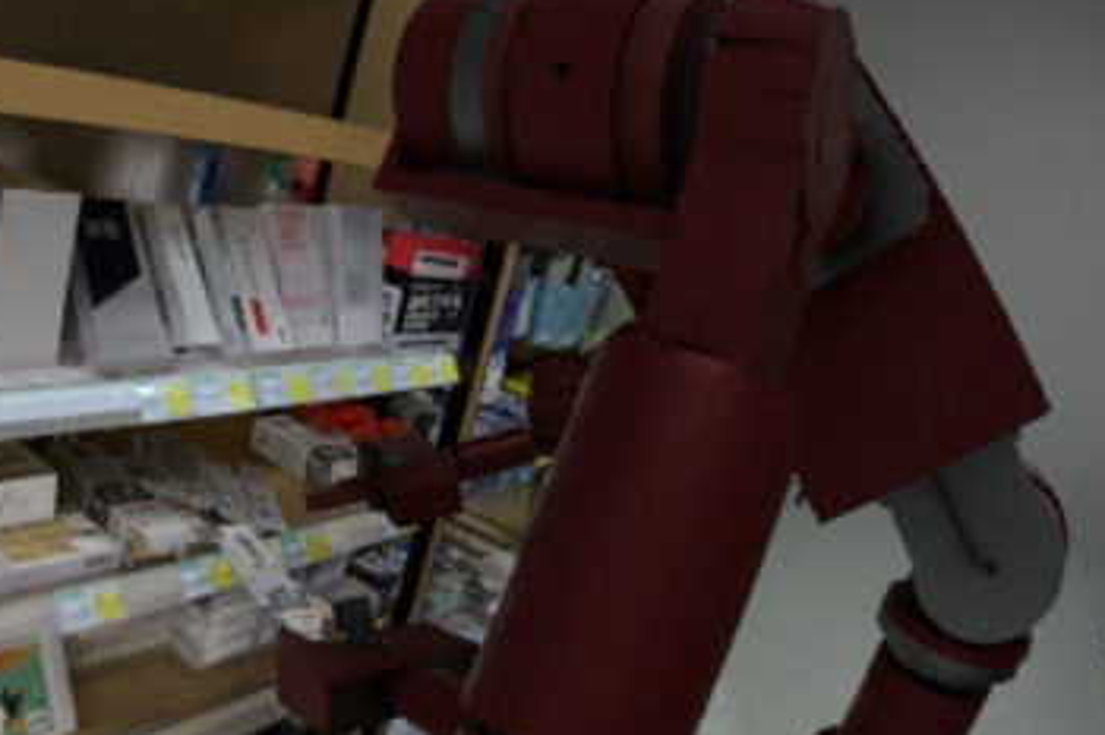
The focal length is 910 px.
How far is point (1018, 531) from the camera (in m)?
0.503
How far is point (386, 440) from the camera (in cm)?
104.0
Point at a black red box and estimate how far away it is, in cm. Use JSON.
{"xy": [408, 269], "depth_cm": 105.4}
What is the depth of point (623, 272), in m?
1.168
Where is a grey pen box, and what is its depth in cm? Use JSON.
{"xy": [115, 276], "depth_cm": 78.2}
